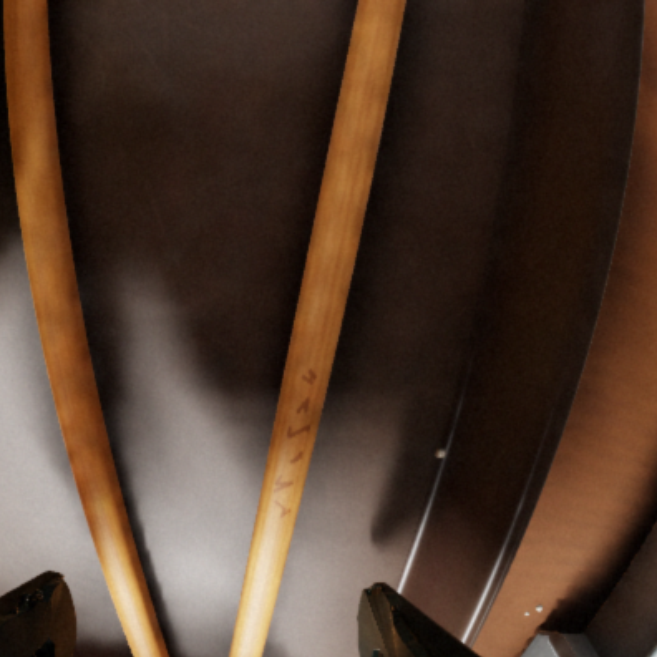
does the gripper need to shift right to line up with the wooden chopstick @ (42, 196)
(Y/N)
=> N.
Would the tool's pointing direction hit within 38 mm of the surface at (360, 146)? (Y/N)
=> N.
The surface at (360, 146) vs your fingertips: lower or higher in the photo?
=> Higher.
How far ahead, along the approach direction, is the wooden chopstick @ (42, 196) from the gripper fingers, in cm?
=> 0.9
